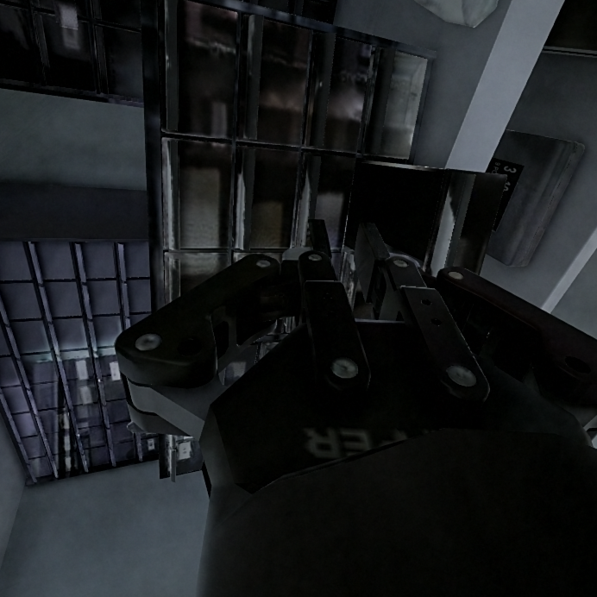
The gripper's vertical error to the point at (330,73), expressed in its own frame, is 69 millimeters up.
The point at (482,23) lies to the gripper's right.
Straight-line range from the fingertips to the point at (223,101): 114 millimeters.
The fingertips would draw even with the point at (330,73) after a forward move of 92 millimeters.
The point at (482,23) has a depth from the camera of 212 millimeters.
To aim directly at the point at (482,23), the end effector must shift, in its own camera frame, up.
